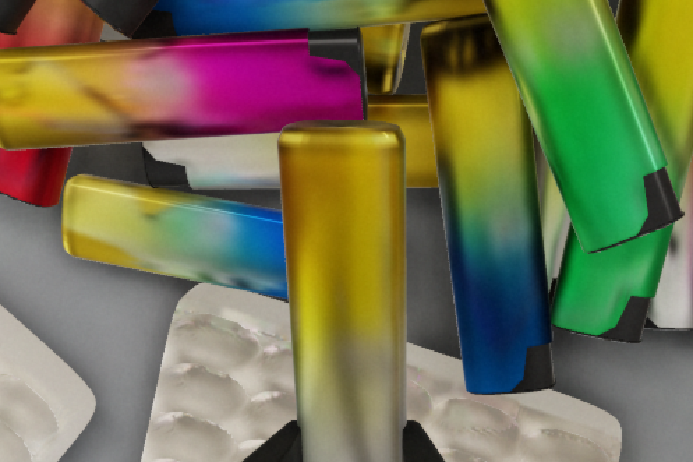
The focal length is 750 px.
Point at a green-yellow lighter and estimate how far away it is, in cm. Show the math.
Pixel: (568, 66)
Edges: (534, 129), (639, 87)
Size in pixels = sqrt((639 - 534)^2 + (129 - 87)^2) = 113 px
Physical size ≈ 2.1 cm
Depth = focal length * physical size / size in pixels = 750 * 2.1 / 113 = 13.9 cm
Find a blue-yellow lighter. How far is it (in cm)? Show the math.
Pixel: (491, 311)
Edges: (467, 15), (516, 393)
Size in pixels = sqrt((516 - 467)^2 + (393 - 15)^2) = 381 px
Physical size ≈ 8.0 cm
Depth = focal length * physical size / size in pixels = 750 * 8.0 / 381 = 15.7 cm
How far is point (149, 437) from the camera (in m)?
0.194
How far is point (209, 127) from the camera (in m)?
0.159
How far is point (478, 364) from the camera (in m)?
0.167
